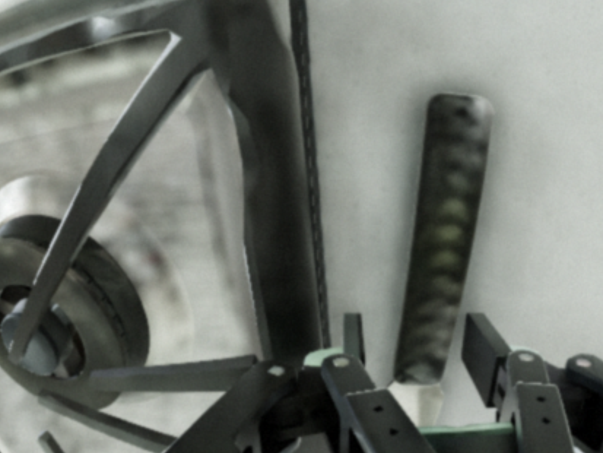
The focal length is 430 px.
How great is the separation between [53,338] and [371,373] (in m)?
0.162

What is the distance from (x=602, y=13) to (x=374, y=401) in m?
0.160

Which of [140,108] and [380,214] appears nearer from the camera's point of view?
[140,108]

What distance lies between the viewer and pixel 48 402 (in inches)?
6.40

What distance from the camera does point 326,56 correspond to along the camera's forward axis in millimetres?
143

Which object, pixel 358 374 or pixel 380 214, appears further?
pixel 380 214

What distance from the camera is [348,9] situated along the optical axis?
0.444ft

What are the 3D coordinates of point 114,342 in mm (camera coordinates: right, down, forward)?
(-92, 55, 191)

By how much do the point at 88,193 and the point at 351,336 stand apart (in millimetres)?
97

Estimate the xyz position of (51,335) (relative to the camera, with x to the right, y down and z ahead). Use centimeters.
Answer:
(-12.9, 5.4, 18.9)

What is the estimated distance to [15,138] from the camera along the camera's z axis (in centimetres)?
19.4

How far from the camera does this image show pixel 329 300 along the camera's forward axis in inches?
7.10

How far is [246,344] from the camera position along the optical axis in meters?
0.221

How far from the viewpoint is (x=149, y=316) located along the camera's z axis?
8.46 inches

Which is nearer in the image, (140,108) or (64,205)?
(140,108)

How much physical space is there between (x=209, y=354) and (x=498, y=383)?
16.3 cm

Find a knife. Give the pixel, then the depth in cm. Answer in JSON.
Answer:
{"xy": [440, 189], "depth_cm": 14.0}

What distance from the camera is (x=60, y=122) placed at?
0.188 m
